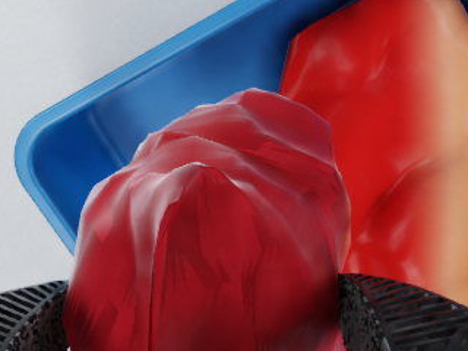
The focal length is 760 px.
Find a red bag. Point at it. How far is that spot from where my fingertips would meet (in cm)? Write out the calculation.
Where the fingertips would meet: at (210, 260), depth ≈ 22.0 cm
Red bag: at (164, 326), depth ≈ 15.1 cm
Ahead = object depth - fingertip depth = 15.1 - 22.0 = -6.9 cm
Right of the fingertips ≈ -0.6 cm
Down from the fingertips ≈ 0.6 cm
Distance = √(ahead² + right² + down²) = √((-6.9)² + (-0.6)² + 0.6²) = 7.0 cm
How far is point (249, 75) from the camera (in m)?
0.32
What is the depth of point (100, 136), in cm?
33.1
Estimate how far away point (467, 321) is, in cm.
16.8
